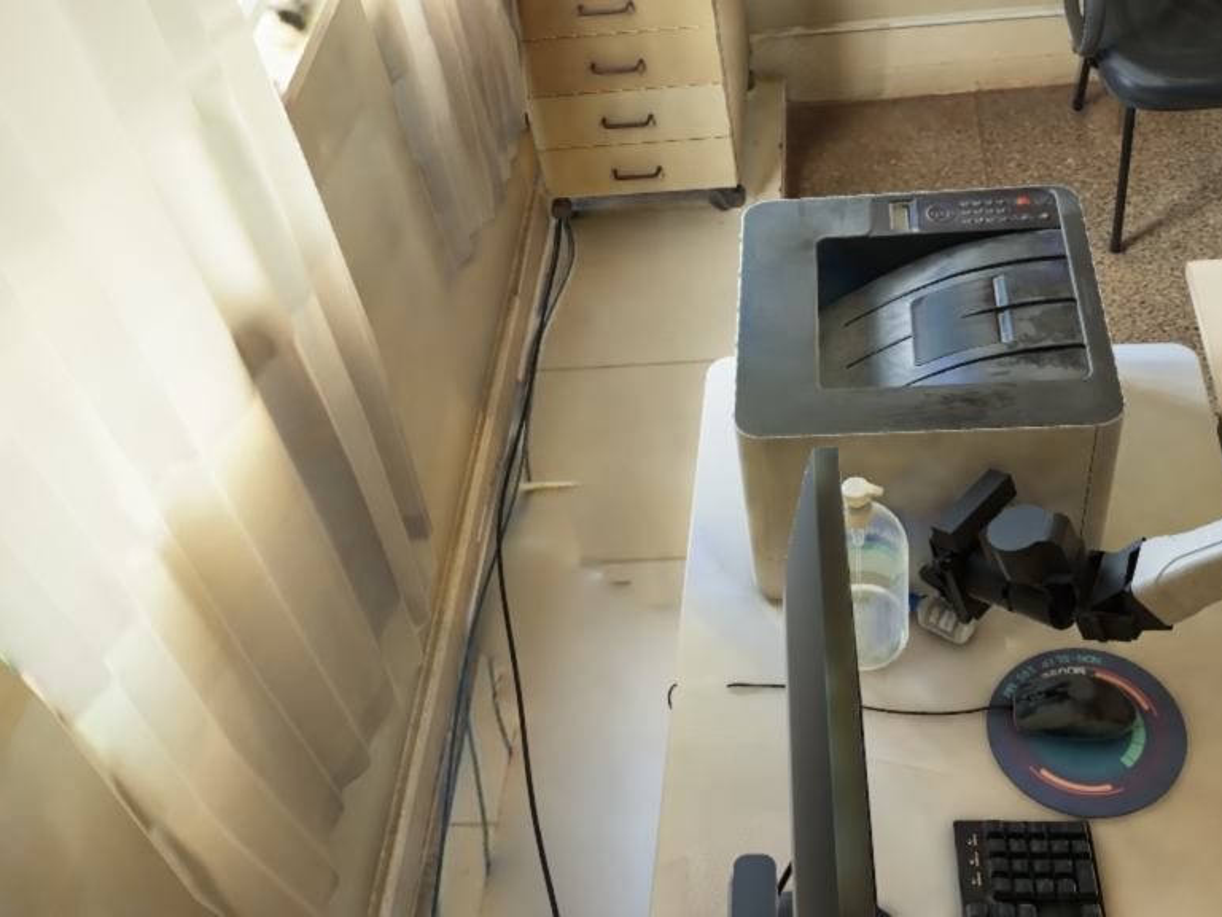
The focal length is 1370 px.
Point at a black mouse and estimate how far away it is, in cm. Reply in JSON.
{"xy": [1074, 706], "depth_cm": 134.2}
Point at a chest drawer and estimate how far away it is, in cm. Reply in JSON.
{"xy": [579, 169], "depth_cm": 299.1}
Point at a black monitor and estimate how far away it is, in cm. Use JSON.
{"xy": [817, 757], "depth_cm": 86.7}
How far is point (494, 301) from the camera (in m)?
2.73
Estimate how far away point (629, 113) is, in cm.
287.5
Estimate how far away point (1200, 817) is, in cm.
129.4
